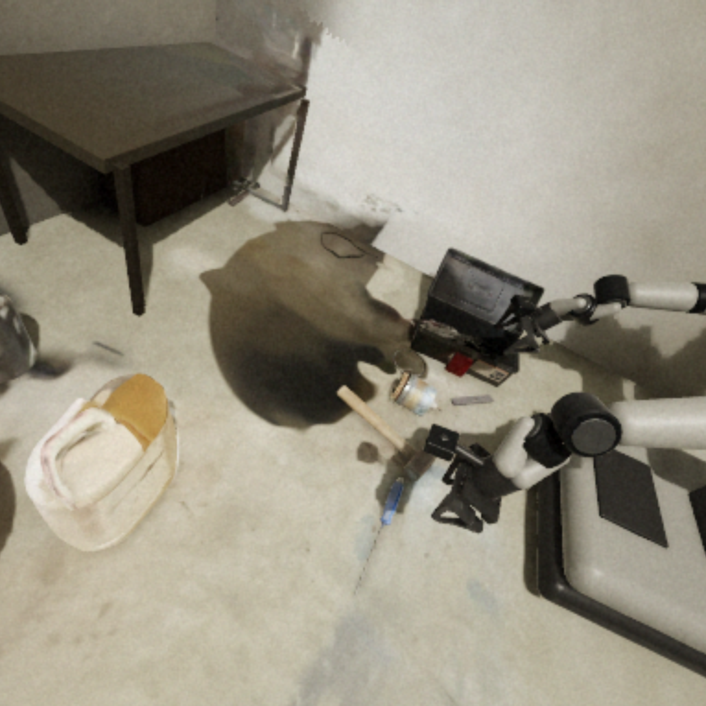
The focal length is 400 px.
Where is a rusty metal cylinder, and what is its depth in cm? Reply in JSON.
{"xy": [424, 397], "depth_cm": 103.6}
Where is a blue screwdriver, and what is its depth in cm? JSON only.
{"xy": [399, 487], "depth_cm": 91.1}
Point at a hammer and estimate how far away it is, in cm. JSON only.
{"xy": [419, 458], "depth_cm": 96.0}
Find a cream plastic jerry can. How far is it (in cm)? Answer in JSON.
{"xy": [98, 458], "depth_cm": 55.6}
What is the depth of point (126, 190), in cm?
79.1
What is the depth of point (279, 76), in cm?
130.8
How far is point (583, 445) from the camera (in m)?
0.466
